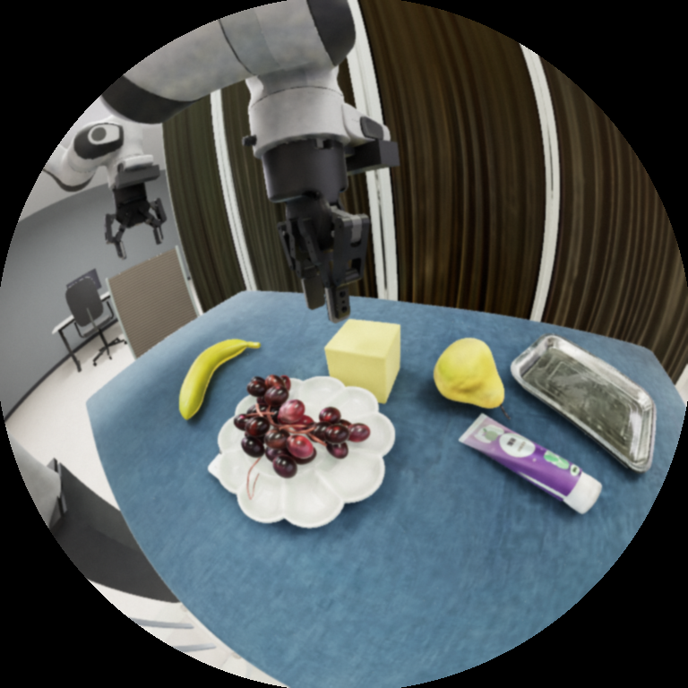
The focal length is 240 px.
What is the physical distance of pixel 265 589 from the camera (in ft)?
0.361

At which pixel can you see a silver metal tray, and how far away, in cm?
(576, 378), 23.5 cm

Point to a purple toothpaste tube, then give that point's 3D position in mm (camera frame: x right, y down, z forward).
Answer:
[493, 441], at (147, 96, 192)

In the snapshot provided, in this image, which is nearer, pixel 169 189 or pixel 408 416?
pixel 408 416

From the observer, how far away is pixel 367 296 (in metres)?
0.656

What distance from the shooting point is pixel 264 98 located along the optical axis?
4.31 inches

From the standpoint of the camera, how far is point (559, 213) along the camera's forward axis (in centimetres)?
36.7

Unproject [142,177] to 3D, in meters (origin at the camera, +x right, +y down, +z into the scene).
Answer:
(-0.369, -0.305, 0.252)

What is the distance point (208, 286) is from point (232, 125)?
0.736 m

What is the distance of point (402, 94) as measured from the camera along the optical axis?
1.055ft

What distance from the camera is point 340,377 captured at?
0.277 meters

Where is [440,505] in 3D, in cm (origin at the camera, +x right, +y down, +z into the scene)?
(8.2, 13.8, 16.2)

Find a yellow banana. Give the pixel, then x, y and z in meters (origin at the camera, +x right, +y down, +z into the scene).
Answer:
[191, 404], at (-0.204, 0.081, 0.269)

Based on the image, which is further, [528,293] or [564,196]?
[528,293]

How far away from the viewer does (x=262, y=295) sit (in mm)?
664

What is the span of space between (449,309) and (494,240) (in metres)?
0.249

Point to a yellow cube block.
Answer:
(365,348)

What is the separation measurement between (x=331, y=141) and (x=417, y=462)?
293mm

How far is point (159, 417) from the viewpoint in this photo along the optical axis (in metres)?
0.280

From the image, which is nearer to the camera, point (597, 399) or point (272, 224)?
point (597, 399)

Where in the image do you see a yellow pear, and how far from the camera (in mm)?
[470, 374], 218 mm

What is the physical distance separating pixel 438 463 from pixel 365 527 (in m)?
0.091
